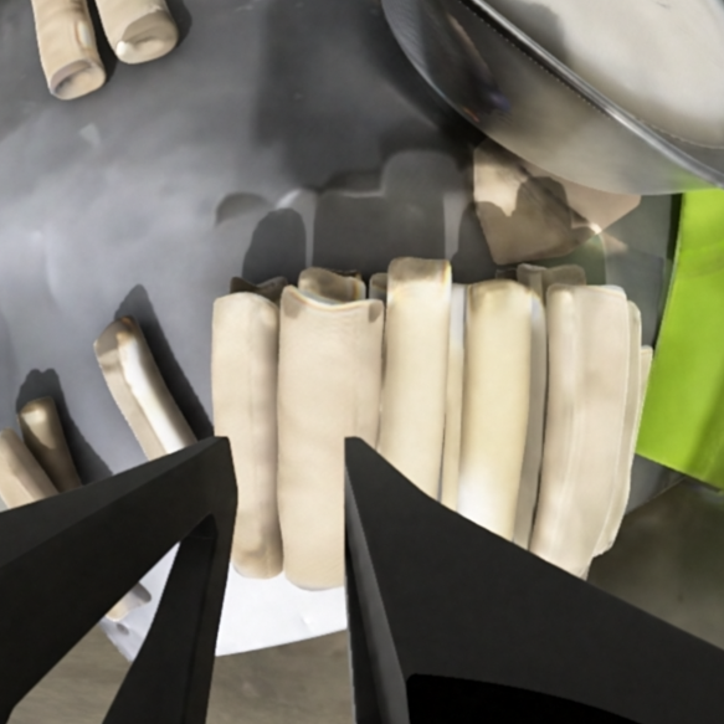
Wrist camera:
Compute the depth of the beige cylindrical roll at (x=137, y=3) in camera coordinates. Report lengths in cm. No need to be exact.
11
Need the camera-distance difference: the point at (x=666, y=438) minus the point at (x=329, y=323). Report lengths in cm. No need to be exact.
5
Is the point at (x=50, y=461) in excess of 7 cm from the lens?
Yes.
Which is at less depth: the point at (x=451, y=358) or the point at (x=653, y=596)?
point at (x=451, y=358)
Camera distance of the point at (x=437, y=378), in cm? No need to be exact.
12
